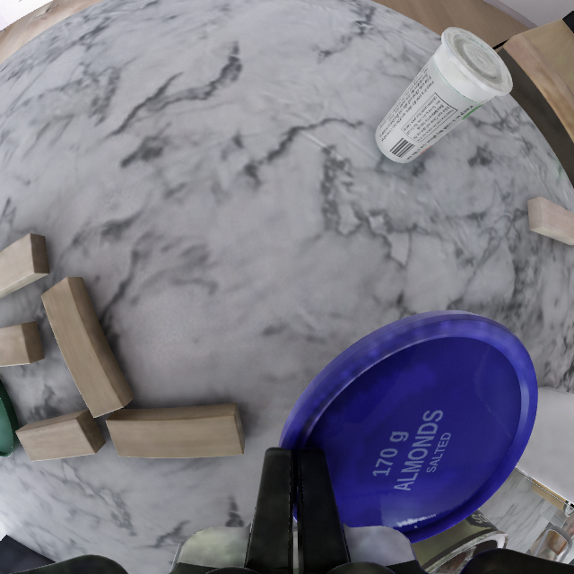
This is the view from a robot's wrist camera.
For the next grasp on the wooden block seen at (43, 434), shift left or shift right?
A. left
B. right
A
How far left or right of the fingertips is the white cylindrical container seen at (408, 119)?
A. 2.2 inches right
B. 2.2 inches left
A
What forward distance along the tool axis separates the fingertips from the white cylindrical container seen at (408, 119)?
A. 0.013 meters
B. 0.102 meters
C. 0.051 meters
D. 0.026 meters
C
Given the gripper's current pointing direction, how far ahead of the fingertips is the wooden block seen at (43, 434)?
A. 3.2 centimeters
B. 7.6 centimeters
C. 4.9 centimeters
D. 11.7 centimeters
C
